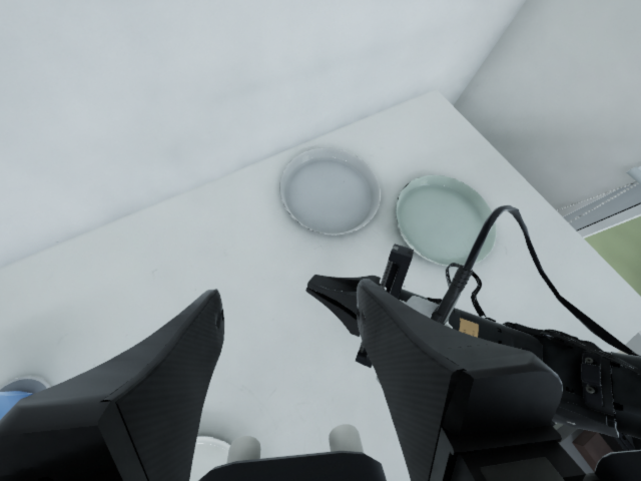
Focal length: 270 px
Query: Estimate the camera's range to point (293, 294).
Result: 0.441 m
Query: Tell me how far it is between the grey oval dish at pixel (344, 190) and point (261, 260).
Result: 0.202 m
Query: Say the depth of the grey oval dish at pixel (344, 190).
Result: 0.524 m
Query: Point (53, 280) is how far from the camera?
Result: 0.399 m
Query: depth of point (170, 197)
Result: 0.476 m
Query: I need the actual distance from point (499, 15) to point (53, 280), not the on-screen one.
Result: 0.937 m
